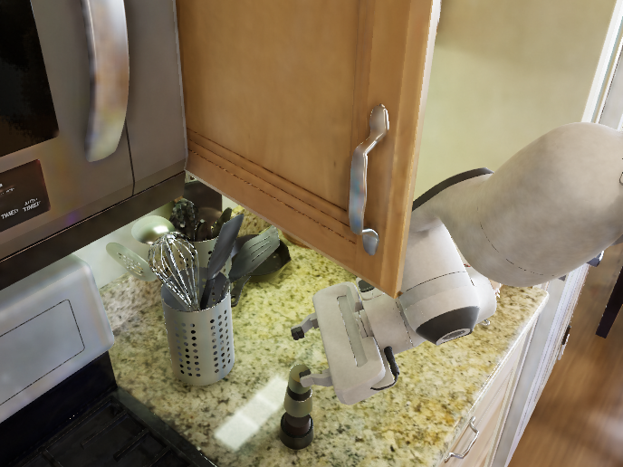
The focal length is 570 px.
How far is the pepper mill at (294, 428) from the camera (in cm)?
92.2
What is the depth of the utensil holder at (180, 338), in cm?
97.8
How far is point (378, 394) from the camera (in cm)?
99.9
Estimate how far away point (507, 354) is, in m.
1.080
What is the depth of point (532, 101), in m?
1.090
